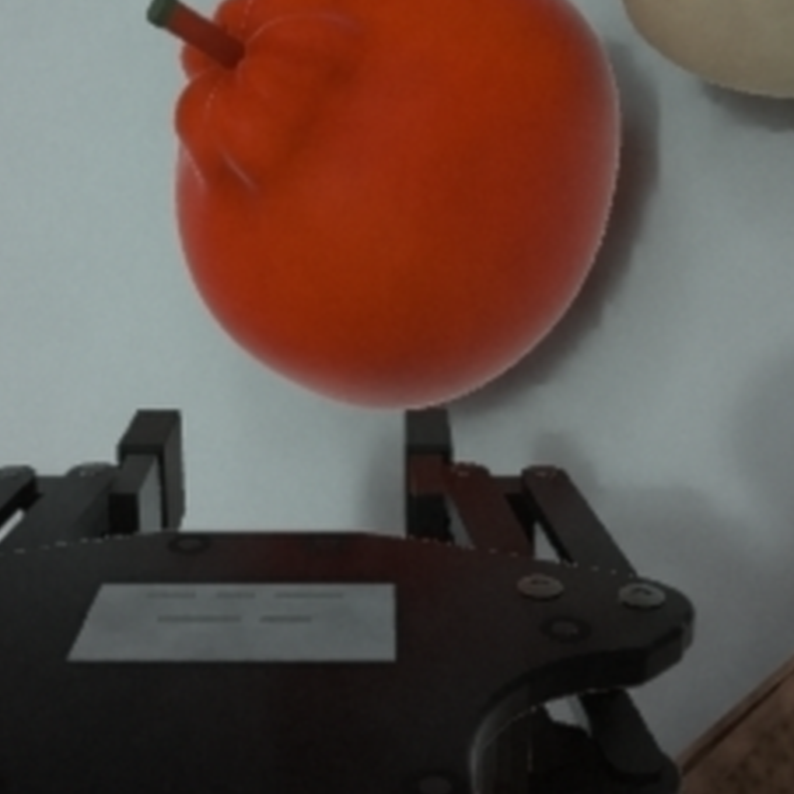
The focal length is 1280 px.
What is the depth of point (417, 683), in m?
0.114
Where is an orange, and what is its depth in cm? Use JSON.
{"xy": [417, 89], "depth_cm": 19.5}
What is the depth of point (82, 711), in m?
0.109
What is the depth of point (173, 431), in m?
0.188
